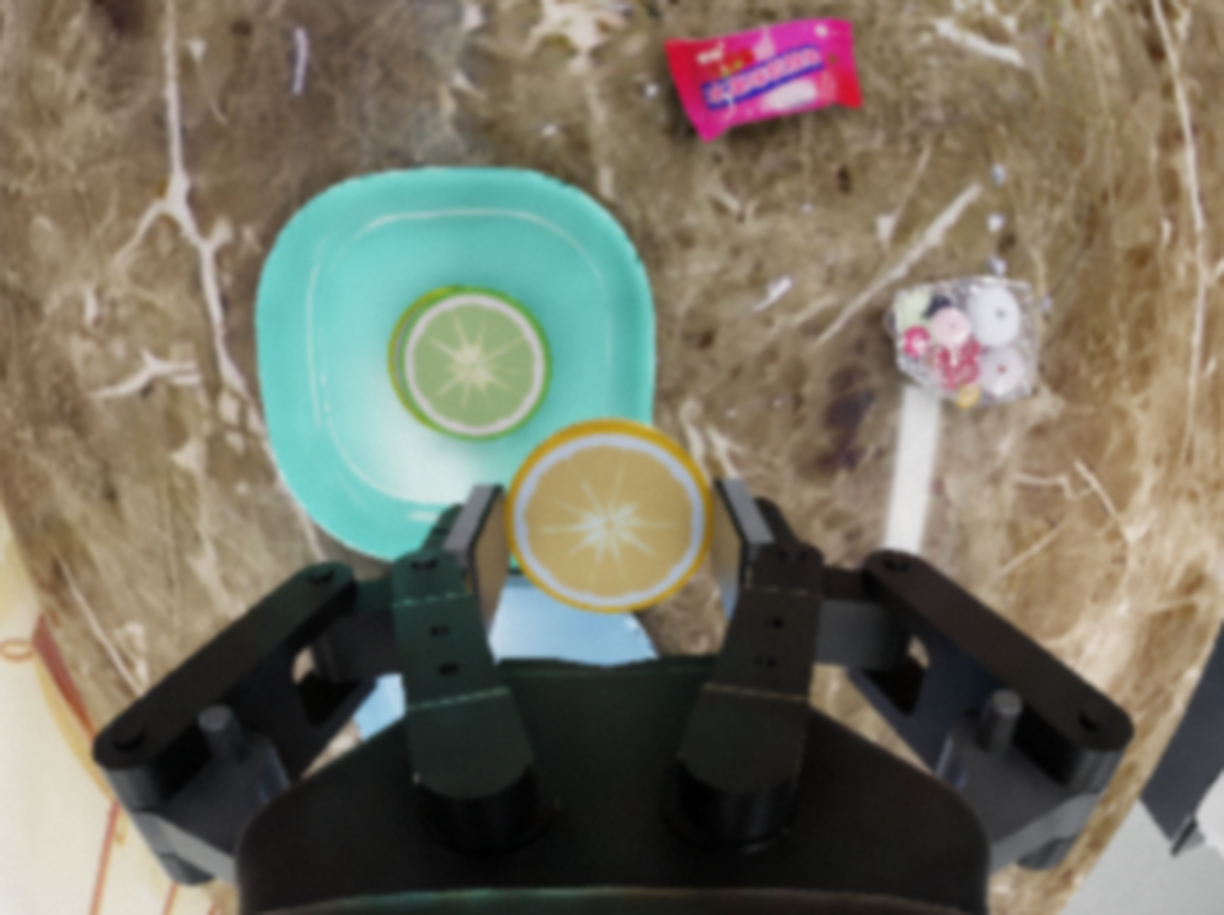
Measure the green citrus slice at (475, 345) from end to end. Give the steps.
Actual span: about 4.9 cm
Opposite edges: (475, 285), (475, 439)
Span in pixels = 439 - 285 = 154 px
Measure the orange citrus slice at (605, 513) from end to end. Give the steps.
Actual span: about 4.9 cm
Opposite edges: (538, 446), (679, 587)
Span in pixels = sqrt((679 - 538)^2 + (587 - 446)^2) = 199 px
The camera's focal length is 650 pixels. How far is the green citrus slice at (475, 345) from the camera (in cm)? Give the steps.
Distance from the camera = focal length * actual span / span in pixels = 650 * 4.9 / 154 = 20.7 cm
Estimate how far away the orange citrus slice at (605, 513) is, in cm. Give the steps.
Distance from the camera = focal length * actual span / span in pixels = 650 * 4.9 / 199 = 16.0 cm
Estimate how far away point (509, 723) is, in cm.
6.2
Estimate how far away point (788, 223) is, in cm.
20.5
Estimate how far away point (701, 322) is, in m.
0.217
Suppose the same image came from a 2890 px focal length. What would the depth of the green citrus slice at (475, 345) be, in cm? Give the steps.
Distance from the camera = focal length * actual span / span in pixels = 2890 * 4.9 / 154 = 92.0 cm
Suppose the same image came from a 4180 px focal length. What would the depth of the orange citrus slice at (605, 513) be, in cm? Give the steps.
Distance from the camera = focal length * actual span / span in pixels = 4180 * 4.9 / 199 = 102.9 cm
